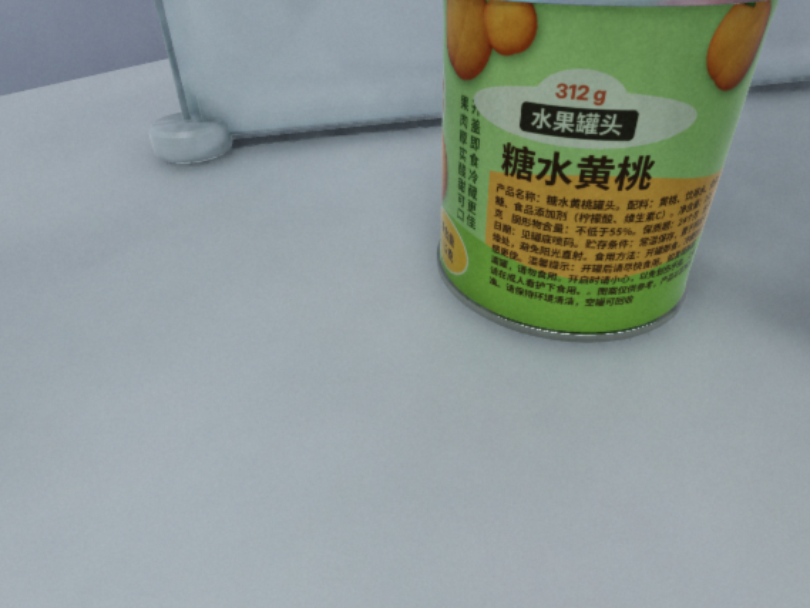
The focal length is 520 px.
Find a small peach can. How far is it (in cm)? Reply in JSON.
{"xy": [563, 130], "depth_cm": 10.6}
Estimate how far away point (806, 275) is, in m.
0.16
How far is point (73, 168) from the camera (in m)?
0.23
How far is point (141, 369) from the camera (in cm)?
12.7
